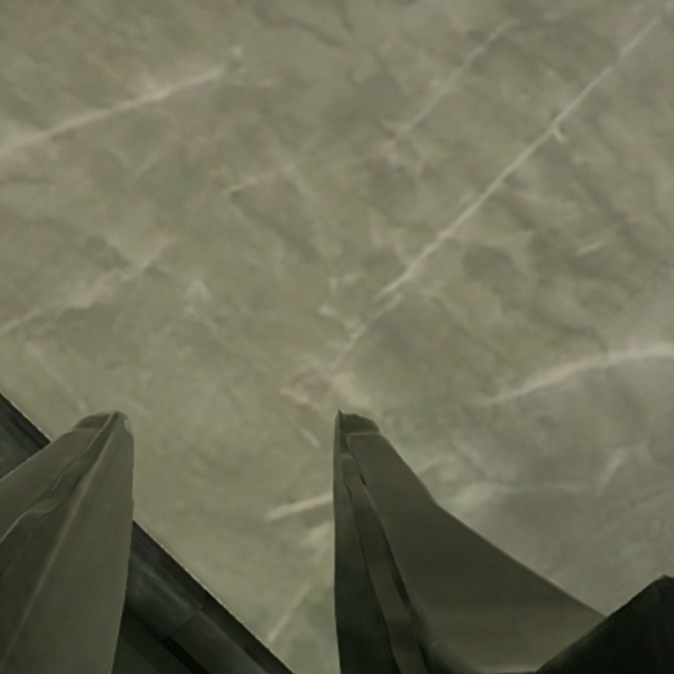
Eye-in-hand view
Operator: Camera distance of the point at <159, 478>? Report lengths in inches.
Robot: 10.3in.
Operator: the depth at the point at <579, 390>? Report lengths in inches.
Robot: 10.1in.
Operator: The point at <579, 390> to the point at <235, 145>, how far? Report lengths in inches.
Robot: 3.8in.
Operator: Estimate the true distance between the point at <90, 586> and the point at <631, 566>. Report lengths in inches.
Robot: 7.1in.
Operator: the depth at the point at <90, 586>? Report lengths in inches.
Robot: 4.7in.
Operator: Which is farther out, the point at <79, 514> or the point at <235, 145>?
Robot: The point at <235, 145>.
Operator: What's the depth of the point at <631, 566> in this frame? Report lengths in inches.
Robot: 10.6in.
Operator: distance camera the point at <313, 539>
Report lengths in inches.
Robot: 10.5in.
